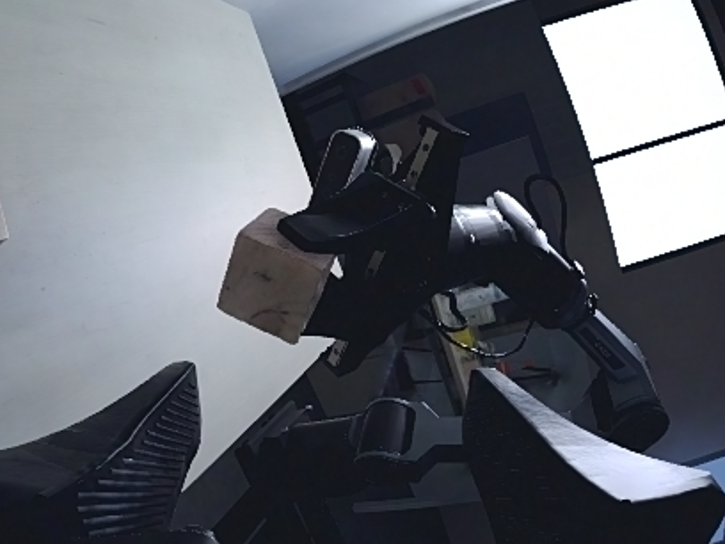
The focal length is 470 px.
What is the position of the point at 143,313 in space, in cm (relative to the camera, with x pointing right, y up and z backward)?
(-22.9, -4.4, -45.6)

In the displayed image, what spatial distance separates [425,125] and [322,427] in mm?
418

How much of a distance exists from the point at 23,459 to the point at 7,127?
0.427 metres

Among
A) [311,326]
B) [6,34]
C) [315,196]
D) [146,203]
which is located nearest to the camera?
[311,326]

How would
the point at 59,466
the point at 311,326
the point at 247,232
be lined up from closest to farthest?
1. the point at 59,466
2. the point at 247,232
3. the point at 311,326

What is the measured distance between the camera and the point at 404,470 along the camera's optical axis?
48.2 centimetres

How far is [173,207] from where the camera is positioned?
0.544m

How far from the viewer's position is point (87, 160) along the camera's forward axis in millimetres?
430

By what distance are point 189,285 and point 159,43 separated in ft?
1.185

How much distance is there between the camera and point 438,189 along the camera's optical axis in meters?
0.242

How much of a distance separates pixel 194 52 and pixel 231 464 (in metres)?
1.358

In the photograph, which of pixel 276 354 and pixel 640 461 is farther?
pixel 276 354

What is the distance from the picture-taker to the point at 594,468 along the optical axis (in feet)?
0.220

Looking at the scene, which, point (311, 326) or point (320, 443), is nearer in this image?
point (311, 326)

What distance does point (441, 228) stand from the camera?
0.800ft

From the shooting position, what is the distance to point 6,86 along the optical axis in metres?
0.340

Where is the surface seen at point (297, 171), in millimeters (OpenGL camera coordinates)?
(-126, 196, -902)

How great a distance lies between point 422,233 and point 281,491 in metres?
0.455

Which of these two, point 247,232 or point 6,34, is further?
point 6,34

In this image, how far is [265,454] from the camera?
0.542 meters

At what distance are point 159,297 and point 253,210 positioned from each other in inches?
10.51

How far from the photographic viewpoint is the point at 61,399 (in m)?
0.337

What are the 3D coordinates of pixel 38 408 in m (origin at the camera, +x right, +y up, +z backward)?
(-0.265, -0.113, -0.313)
